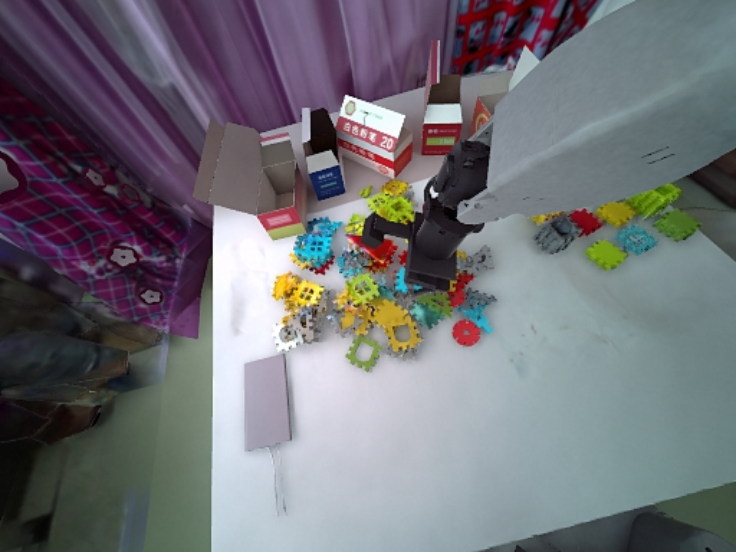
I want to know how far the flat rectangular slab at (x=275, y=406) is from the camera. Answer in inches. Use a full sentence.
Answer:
The distance from the camera to the flat rectangular slab at (x=275, y=406) comes out to 17.6 inches.
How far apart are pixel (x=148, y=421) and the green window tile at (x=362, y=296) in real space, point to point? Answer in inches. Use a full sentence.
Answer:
Between pixel (x=148, y=421) and the green window tile at (x=362, y=296), the distance is 36.5 inches.
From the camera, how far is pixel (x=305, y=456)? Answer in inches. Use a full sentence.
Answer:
From the lens, pixel (x=305, y=456) is about 16.4 inches away.
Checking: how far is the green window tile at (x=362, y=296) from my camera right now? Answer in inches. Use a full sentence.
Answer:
Along the camera's viewing axis, the green window tile at (x=362, y=296) is 19.3 inches out.
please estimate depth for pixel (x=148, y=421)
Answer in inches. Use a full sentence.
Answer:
The estimated depth of pixel (x=148, y=421) from the camera is 36.2 inches.
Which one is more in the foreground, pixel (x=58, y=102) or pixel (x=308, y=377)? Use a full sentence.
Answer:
Between pixel (x=58, y=102) and pixel (x=308, y=377), the one closer to the camera is pixel (x=308, y=377).
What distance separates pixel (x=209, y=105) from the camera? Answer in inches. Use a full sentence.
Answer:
The camera is separated from pixel (x=209, y=105) by 27.2 inches.
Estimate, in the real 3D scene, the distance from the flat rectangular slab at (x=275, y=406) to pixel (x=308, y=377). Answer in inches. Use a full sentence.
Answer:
The real-world distance between the flat rectangular slab at (x=275, y=406) and pixel (x=308, y=377) is approximately 2.5 inches.
